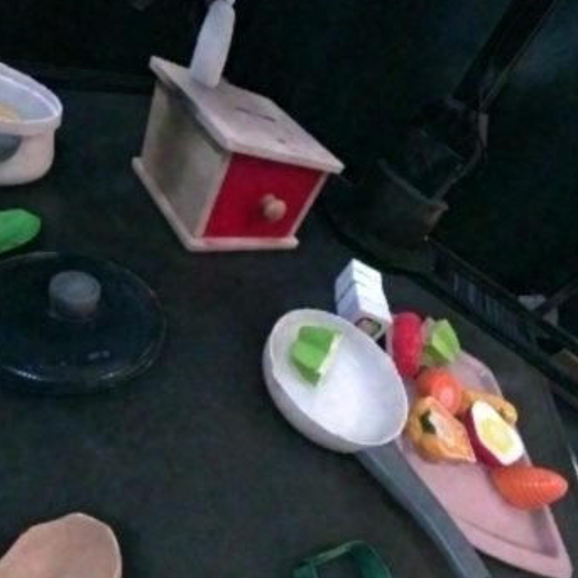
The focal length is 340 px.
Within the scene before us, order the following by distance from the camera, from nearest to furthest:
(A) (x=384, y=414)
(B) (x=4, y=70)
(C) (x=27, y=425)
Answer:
1. (C) (x=27, y=425)
2. (A) (x=384, y=414)
3. (B) (x=4, y=70)

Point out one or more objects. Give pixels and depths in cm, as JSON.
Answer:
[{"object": "dark round cookware", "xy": [12, 345], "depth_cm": 16.9}, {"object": "green band", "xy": [305, 572], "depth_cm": 15.7}, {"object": "white pan", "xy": [369, 382], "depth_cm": 29.1}]

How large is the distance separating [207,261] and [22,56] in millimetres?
355

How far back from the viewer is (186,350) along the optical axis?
237 mm

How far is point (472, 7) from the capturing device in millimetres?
601

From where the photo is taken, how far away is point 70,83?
454 mm

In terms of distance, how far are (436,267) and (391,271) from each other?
15.8 cm

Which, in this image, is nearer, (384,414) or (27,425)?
(27,425)

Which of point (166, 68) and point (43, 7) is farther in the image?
point (43, 7)

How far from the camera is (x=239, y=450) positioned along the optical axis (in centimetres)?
20.1

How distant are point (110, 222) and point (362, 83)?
1.785ft

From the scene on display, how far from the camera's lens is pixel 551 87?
577 millimetres

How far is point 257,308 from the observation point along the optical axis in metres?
0.308

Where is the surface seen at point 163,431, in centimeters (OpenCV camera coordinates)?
(-7.2, 8.3, 18.7)

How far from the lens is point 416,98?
0.647m

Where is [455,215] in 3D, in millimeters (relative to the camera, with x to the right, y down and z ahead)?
(322, -136, 703)

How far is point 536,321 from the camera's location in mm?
643

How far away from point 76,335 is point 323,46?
658 mm
